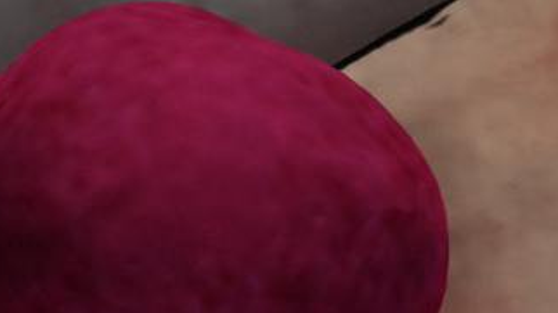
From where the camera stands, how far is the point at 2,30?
208 mm

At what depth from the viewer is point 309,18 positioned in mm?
211

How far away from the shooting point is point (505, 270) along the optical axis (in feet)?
0.465

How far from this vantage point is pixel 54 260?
94 mm

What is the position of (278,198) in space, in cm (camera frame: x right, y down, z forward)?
(0.0, 0.3, 9.0)

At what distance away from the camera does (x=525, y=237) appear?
14.2 cm

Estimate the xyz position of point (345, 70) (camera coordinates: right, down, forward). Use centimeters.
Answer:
(0.8, -1.1, 17.5)

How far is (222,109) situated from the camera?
92 millimetres

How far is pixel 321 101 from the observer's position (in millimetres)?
95

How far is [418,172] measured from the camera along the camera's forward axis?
0.098 meters

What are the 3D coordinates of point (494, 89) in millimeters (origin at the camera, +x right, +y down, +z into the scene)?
(23, -7, 152)

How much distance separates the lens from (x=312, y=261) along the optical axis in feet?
0.299
